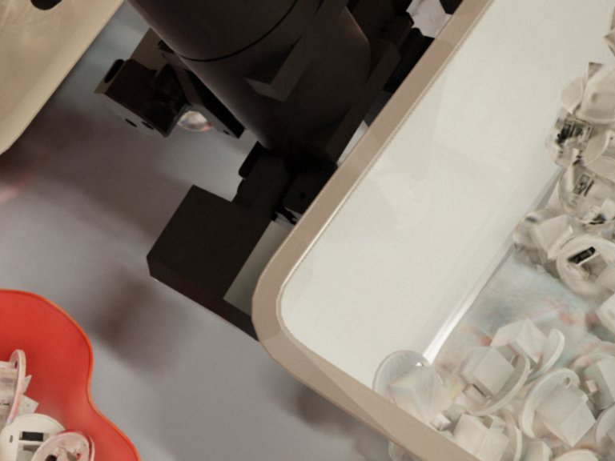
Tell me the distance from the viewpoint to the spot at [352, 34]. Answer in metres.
0.307 m
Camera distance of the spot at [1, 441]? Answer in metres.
0.365 m
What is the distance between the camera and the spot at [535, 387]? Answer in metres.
0.354 m
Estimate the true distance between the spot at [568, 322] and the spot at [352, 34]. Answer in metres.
0.172 m
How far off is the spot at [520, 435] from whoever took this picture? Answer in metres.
0.360 m
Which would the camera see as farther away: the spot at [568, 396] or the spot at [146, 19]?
the spot at [568, 396]
